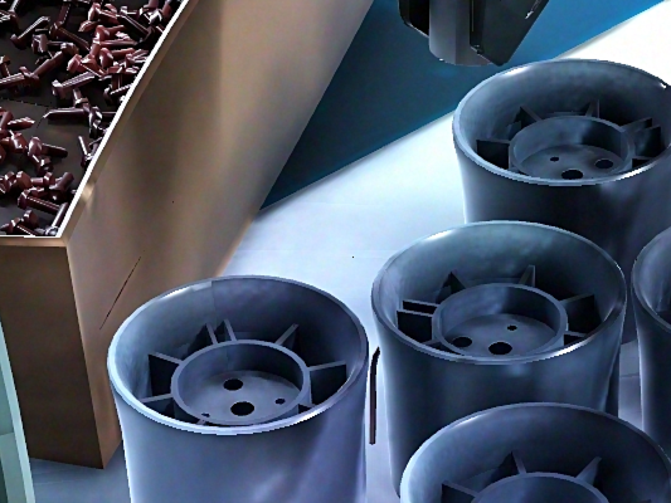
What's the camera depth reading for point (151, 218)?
771 mm
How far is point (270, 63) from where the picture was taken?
844 mm
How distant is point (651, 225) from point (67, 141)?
145 mm
